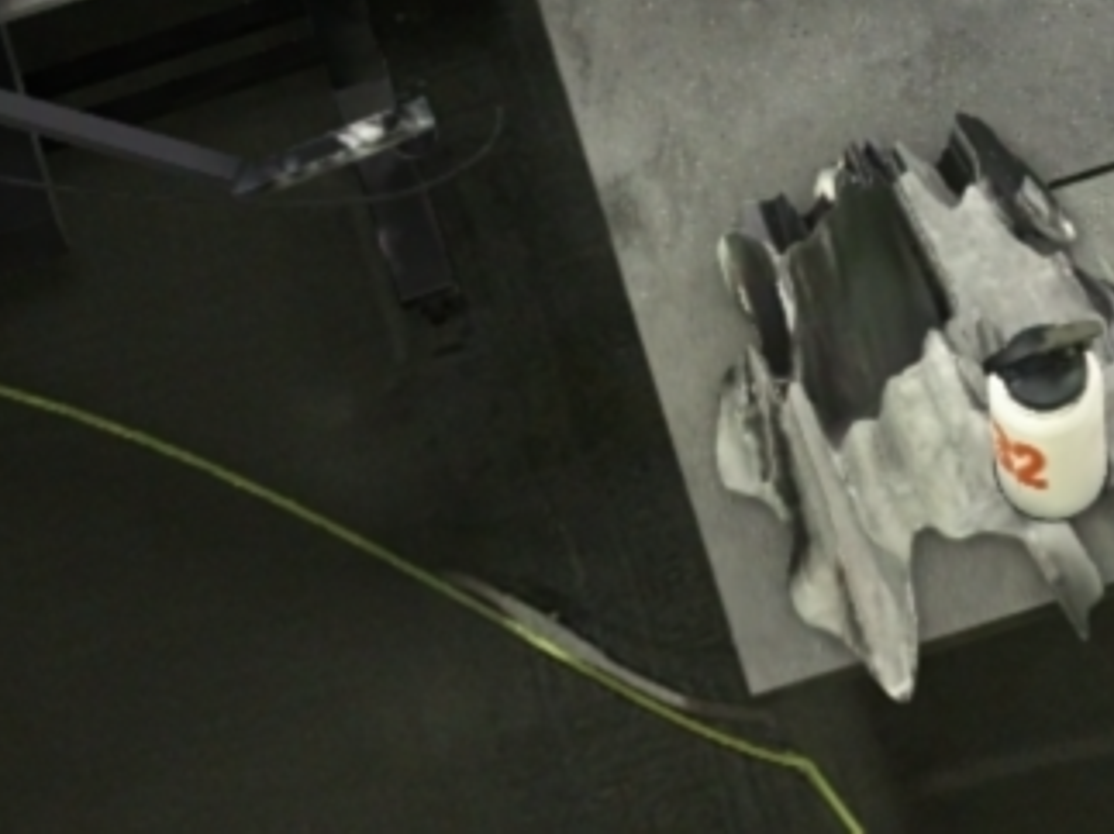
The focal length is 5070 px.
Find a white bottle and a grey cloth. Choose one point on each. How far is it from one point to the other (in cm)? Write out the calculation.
White bottle: pixel (1043, 473), depth ~ 409.7 cm
Grey cloth: pixel (870, 418), depth ~ 423.1 cm
Offset across the image ~ 14.8 cm
Depth offset = 423.1 - 409.7 = 13.4 cm
Straight-line distance = sqrt(offset across the image**2 + depth offset**2) = sqrt(14.8**2 + 13.4**2) = 20.0 cm
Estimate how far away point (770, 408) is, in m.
4.183
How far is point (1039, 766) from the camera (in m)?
5.089
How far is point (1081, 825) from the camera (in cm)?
505.9
